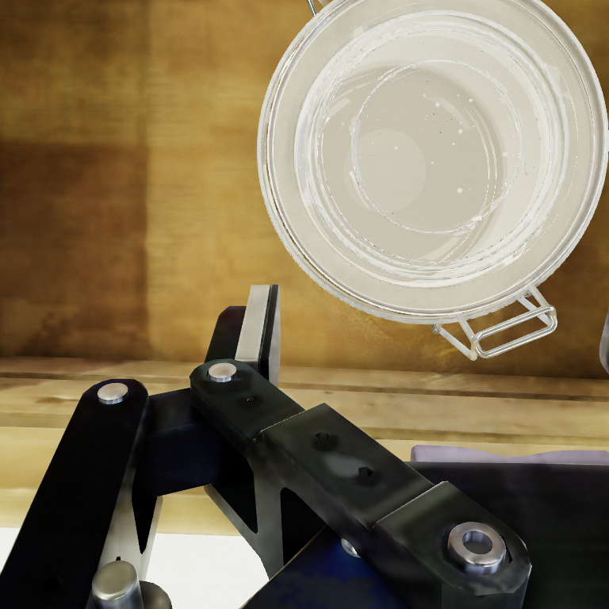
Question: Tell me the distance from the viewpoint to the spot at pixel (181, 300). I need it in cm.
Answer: 26.9

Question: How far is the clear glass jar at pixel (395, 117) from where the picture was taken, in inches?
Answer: 6.4

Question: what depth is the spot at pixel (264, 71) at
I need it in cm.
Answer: 25.7

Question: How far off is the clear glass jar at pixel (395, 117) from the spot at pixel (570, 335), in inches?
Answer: 5.9

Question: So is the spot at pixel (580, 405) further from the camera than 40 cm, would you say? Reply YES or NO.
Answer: NO.

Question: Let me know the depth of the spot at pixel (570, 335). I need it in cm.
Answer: 26.7

